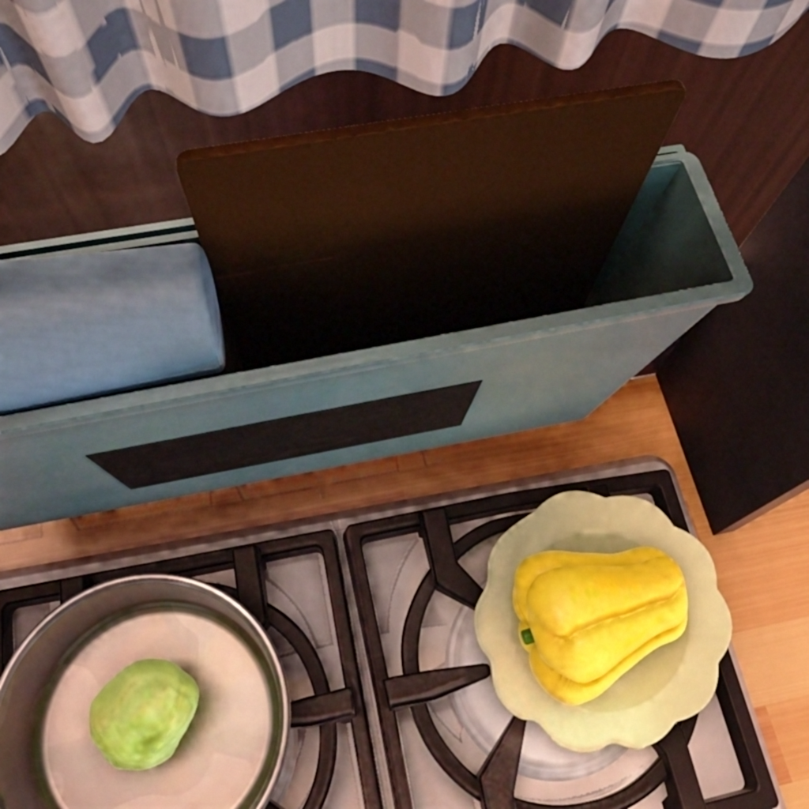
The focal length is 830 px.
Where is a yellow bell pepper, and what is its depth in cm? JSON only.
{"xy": [570, 591], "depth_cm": 26.7}
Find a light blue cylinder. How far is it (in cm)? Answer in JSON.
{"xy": [109, 333], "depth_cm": 18.4}
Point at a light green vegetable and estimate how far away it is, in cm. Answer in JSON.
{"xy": [130, 720], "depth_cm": 25.9}
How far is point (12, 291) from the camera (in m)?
0.182
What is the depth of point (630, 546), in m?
0.307
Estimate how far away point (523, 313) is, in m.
0.282
